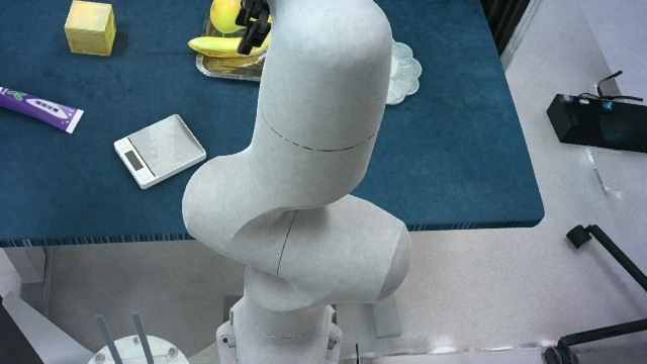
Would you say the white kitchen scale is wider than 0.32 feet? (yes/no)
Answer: Yes.
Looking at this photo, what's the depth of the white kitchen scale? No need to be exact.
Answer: Approx. 4 feet.
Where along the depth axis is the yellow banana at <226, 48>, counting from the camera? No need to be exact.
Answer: Approx. 4 feet.
